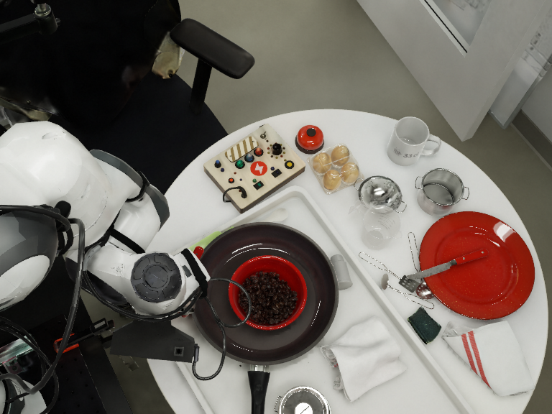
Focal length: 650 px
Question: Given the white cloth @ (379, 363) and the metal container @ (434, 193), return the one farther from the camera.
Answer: metal container

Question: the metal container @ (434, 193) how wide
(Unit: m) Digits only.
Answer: 0.11

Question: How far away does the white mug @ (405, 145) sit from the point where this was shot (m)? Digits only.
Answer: 1.49

